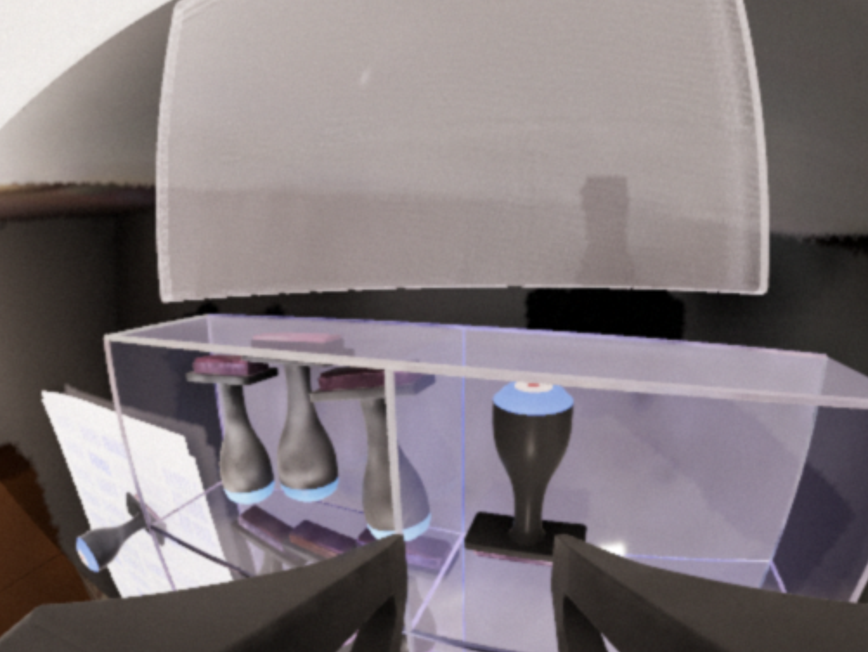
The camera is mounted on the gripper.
Measure the sideways offset of the black stamp located at (524, 425) from the jaws.
=> Right by 12 mm
How far past the fingertips, in the pointing direction, is the blue topped stamp located at (307, 467)?
=> 53 mm
For this frame, decide whether the end effector is aligned with the blue topped stamp located at (307, 467) to within 30 mm. Return a boolean.
=> False
State the lateral offset of point (766, 118) with respect to the gripper tips.
=> Right by 86 mm
Can you tell how far point (602, 332) is from the camera?
=> 131 mm
How far must the arm move sideways so the gripper is aligned with point (602, 332)?
=> Right by 37 mm
what depth is point (766, 118) at
=> 102 mm
